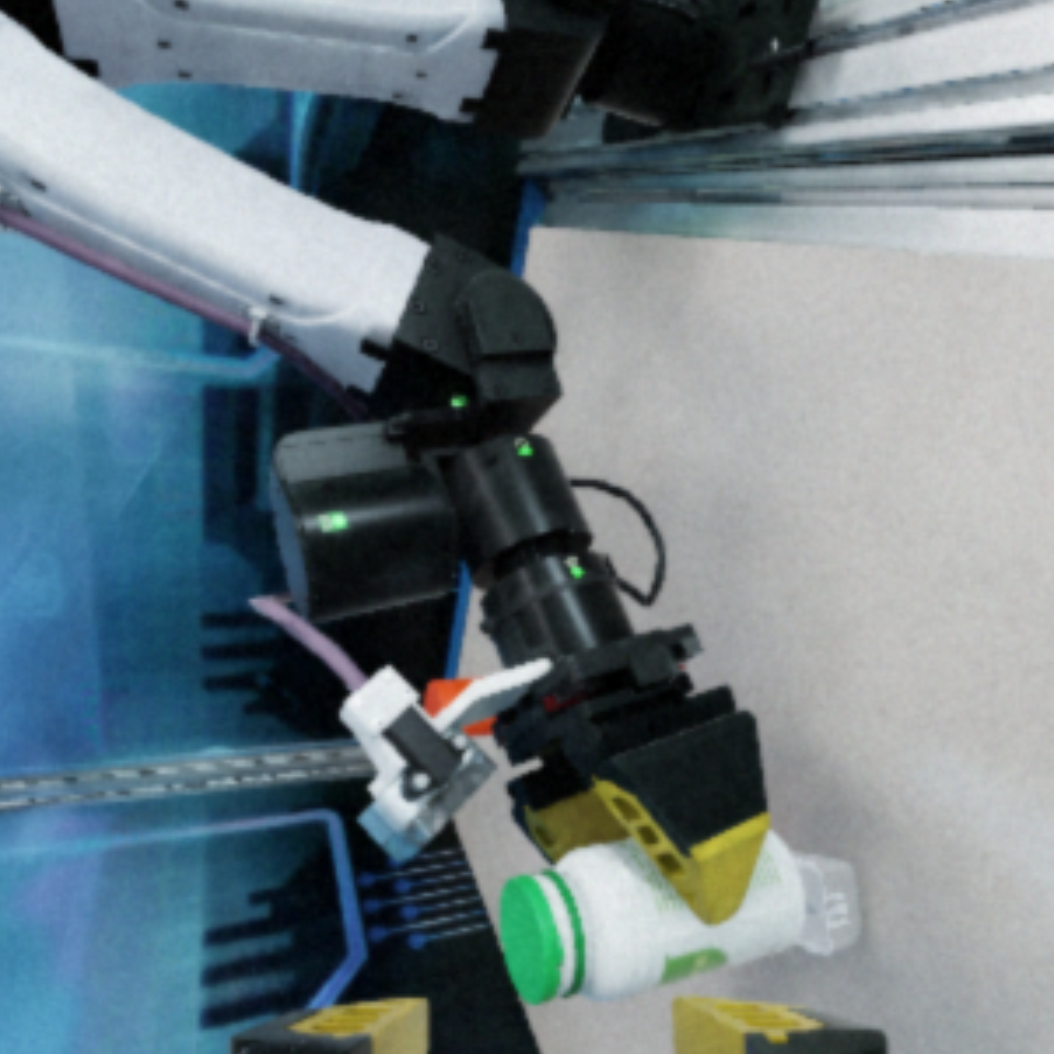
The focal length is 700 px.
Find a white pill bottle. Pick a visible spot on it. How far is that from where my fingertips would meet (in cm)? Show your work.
Where the fingertips would meet: at (552, 1012), depth ≈ 18.4 cm
White pill bottle: at (565, 929), depth ≈ 22.5 cm
Ahead = object depth − fingertip depth = 22.5 − 18.4 = 4.1 cm
Right of the fingertips ≈ 0.5 cm
Down from the fingertips ≈ -0.2 cm
Distance = √(ahead² + right² + down²) = √(4.1² + 0.5² + (-0.2)²) = 4.1 cm
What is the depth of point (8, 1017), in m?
0.614
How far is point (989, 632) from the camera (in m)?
0.275
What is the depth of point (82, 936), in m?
0.690
